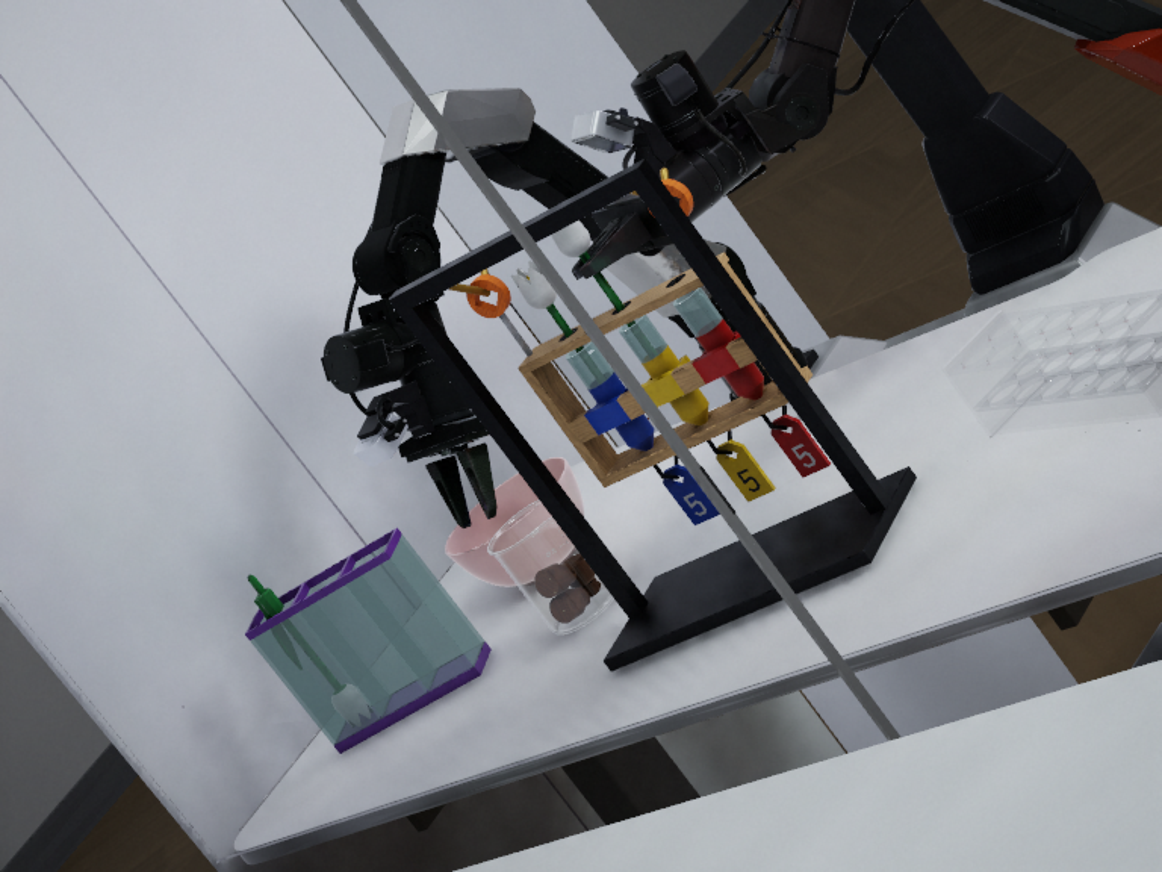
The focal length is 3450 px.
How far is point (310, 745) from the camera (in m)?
3.35
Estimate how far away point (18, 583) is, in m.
3.17
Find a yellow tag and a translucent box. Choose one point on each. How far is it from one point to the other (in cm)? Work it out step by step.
Yellow tag: at (748, 483), depth: about 299.0 cm
Translucent box: at (403, 657), depth: about 321.0 cm
Gap in the image plane: about 35.1 cm
Depth gap = 321.0 - 299.0 = 22.0 cm
Total distance = sqrt(gap in the image plane^2 + depth gap^2) = sqrt(35.1^2 + 22.0^2) = 41.4 cm
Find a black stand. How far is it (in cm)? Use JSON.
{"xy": [692, 603], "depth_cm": 296.4}
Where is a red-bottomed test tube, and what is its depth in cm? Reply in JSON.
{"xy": [707, 323], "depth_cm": 289.7}
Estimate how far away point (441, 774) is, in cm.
304.9
